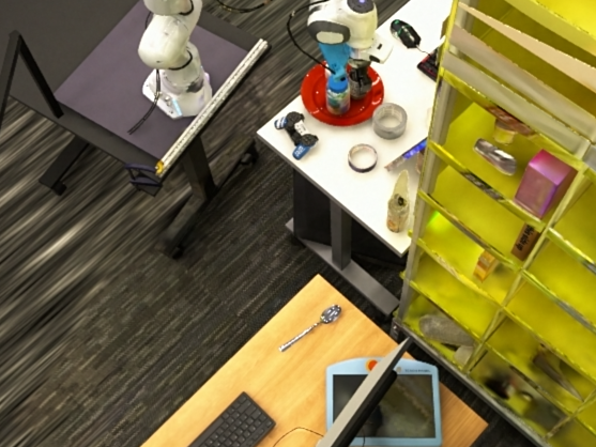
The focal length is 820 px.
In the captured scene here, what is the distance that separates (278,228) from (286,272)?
18.5 centimetres

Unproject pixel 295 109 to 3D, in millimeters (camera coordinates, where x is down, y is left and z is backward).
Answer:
(-353, 7, -2535)

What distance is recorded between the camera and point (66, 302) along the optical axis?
3.08 m

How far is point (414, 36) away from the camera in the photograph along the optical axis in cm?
261.5

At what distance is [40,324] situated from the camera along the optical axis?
3050mm

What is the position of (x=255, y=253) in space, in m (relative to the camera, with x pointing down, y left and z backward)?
(0.116, 0.163, -3.133)

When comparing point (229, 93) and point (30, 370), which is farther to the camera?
point (30, 370)

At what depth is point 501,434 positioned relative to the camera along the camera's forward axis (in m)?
2.80

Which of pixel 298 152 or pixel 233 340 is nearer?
pixel 298 152

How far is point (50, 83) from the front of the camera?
8.567 feet

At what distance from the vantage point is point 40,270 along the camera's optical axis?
10.321ft

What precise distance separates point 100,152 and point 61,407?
103.8 centimetres

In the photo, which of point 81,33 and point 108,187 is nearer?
point 81,33

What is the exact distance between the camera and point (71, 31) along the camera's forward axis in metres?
2.70

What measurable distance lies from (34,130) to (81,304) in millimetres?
819

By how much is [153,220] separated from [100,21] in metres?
0.83

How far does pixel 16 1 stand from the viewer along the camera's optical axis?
108.74 inches
